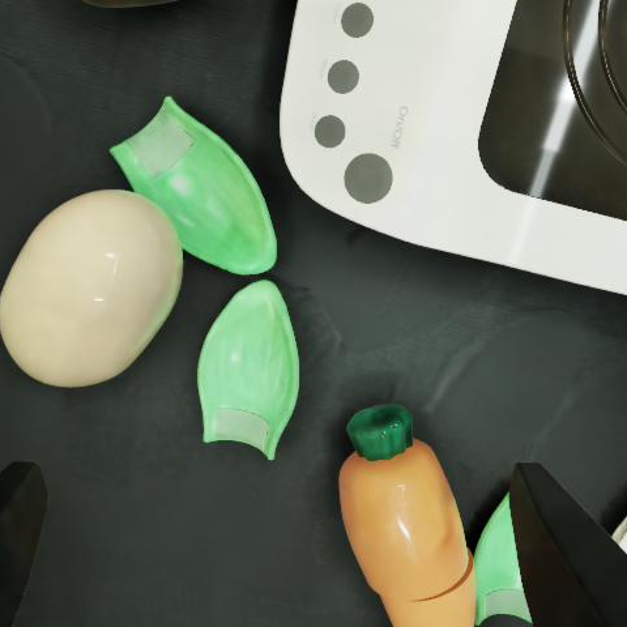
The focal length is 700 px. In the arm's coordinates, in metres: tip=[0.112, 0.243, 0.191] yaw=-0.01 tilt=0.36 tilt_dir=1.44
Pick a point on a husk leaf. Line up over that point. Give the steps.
Husk leaf: pixel (237, 353)
Where the gripper would land: (287, 341)
Offset right in the image ≈ -0.017 m
Offset up in the image ≈ -0.006 m
Image right, in the arm's axes = (cos(yaw), sin(yaw)) = (cos(-0.01), sin(-0.01)) = (1.000, -0.010)
Image up, in the arm's axes = (-sin(yaw), cos(yaw)) = (0.010, 1.000)
Move = offset right · image right + offset up · image up = -0.017 · (1.000, -0.010) + (-0.006) · (0.010, 1.000) = (-0.017, -0.006) m
New position = tip + move = (0.112, 0.243) + (-0.017, -0.006) = (0.095, 0.237) m
Length of the move = √((-0.017)² + (-0.006)²) = 0.018 m
Lined up already (within 0.02 m)? 0.018 < 0.02, so yes
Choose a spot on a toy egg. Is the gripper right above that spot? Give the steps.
Toy egg: pixel (90, 280)
Where the gripper would land: (287, 341)
Offset right in the image ≈ -0.050 m
Offset up in the image ≈ 0.026 m
Image right, in the arm's axes = (cos(yaw), sin(yaw)) = (cos(-0.01), sin(-0.01)) = (1.000, -0.010)
Image up, in the arm's axes = (-sin(yaw), cos(yaw)) = (0.010, 1.000)
Move = offset right · image right + offset up · image up = -0.050 · (1.000, -0.010) + 0.026 · (0.010, 1.000) = (-0.050, 0.026) m
New position = tip + move = (0.112, 0.243) + (-0.050, 0.026) = (0.062, 0.269) m
Length of the move = √((-0.050)² + 0.026²) = 0.056 m
Lined up (within 0.02 m)? 0.056 ≥ 0.02, so no
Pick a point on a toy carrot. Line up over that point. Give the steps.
Toy carrot: pixel (410, 512)
Where the gripper would land: (287, 341)
Offset right in the image ≈ 0.036 m
Offset up in the image ≈ -0.047 m
Image right, in the arm's axes = (cos(yaw), sin(yaw)) = (cos(-0.01), sin(-0.01)) = (1.000, -0.010)
Image up, in the arm's axes = (-sin(yaw), cos(yaw)) = (0.010, 1.000)
Move = offset right · image right + offset up · image up = 0.036 · (1.000, -0.010) + (-0.047) · (0.010, 1.000) = (0.036, -0.047) m
New position = tip + move = (0.112, 0.243) + (0.036, -0.047) = (0.148, 0.196) m
Length of the move = √(0.036² + (-0.047)²) = 0.059 m
Lined up already (within 0.02 m)? 0.059 ≥ 0.02, so no
